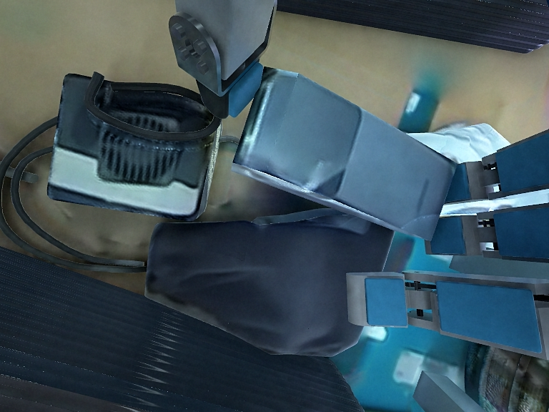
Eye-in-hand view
**please estimate depth for the rectangular box near <402, 170>
Report lengths in centimetres. Return JSON.**
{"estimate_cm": 13.7}

**Estimate the distance between the camera and the dark grey cloth near <286, 292>. Report lengths in centimetres. Return JSON.**
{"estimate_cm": 15.9}

**How far off is the black trays near <437, 28> from whoever took this picture? Report lengths in centimetres. Return JSON.**
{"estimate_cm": 20.3}

**Would the spot at pixel <534, 175> be more than 20 cm from the camera in this shot? Return JSON.**
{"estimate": false}

**Roughly how far is the dark grey cloth near <286, 292> from the black trays near <437, 28> in the actual scene? Report lengths in centimetres. Return JSON.**
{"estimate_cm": 24.8}

**Is distance camera to the black cable near <130, 270> smaller than 30 cm? Return JSON.**
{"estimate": true}

**Estimate the distance between the camera and the spot at pixel <373, 144>. Report lengths in centimetres. Return JSON.**
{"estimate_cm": 12.9}

**Checking: how far is the spot at pixel <414, 279> from my camera right now? Report lengths in centimetres. Return JSON.**
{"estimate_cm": 12.4}

